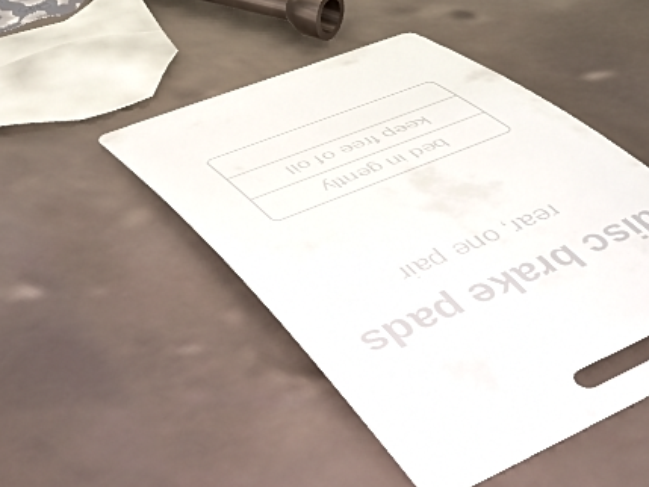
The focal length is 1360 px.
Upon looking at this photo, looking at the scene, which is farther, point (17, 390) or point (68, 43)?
point (68, 43)

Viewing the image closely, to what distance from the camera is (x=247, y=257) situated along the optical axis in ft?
0.94

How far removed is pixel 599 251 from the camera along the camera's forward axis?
0.28 meters

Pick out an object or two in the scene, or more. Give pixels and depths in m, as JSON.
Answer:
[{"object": "white card", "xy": [536, 235], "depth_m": 0.290}]

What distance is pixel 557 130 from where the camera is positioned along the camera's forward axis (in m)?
0.32

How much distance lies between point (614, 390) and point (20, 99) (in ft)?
0.60

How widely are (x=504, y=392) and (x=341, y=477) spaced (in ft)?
0.12

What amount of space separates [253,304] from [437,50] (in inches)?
4.40

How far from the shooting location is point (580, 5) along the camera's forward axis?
0.39 metres

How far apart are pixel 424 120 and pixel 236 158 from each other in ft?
0.15

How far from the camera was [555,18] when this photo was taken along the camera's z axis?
1.258 ft

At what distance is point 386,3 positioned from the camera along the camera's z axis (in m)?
0.40

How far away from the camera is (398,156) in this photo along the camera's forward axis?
0.32m

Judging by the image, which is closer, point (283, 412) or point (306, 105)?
point (283, 412)

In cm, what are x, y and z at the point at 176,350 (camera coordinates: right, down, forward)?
(-3.0, 2.1, 27.6)

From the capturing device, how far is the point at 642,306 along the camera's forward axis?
0.893 feet

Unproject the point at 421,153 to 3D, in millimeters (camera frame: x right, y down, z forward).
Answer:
(23, -21, 317)

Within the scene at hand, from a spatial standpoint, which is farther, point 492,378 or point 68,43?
point 68,43
